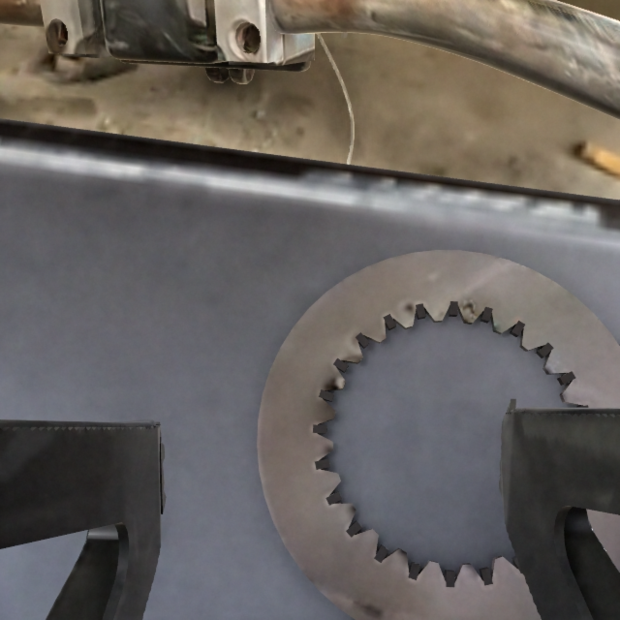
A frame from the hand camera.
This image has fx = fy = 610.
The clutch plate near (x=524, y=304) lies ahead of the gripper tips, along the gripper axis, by 7.5 cm.
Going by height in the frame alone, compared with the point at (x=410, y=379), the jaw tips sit lower.
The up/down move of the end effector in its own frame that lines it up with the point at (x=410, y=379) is 1.1 cm down.
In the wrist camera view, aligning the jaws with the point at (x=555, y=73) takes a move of 6.6 cm to the right and 6.9 cm up.
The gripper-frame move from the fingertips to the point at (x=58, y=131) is 7.6 cm to the left, 5.4 cm up and 10.3 cm forward.
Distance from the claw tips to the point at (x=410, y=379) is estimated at 7.5 cm.
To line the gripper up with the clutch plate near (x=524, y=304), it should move 5.2 cm to the right and 0.8 cm up.
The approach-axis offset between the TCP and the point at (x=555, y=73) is 10.1 cm.
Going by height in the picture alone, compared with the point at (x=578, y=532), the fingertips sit higher.
